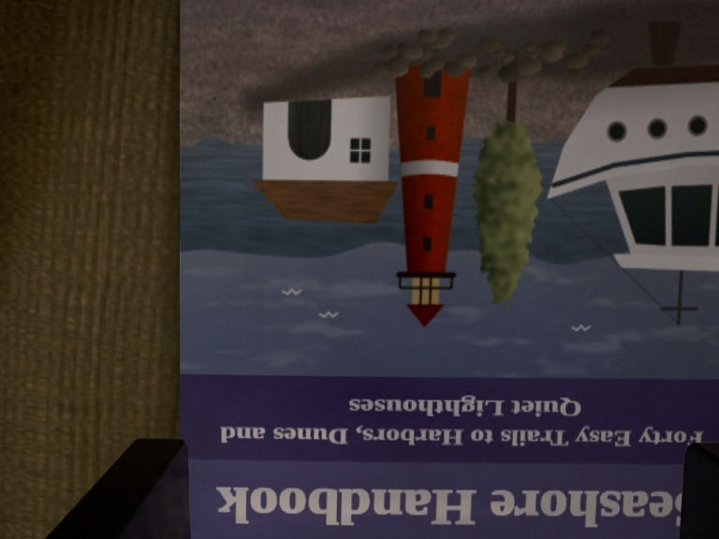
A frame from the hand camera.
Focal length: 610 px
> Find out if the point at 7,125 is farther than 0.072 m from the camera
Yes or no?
Yes.
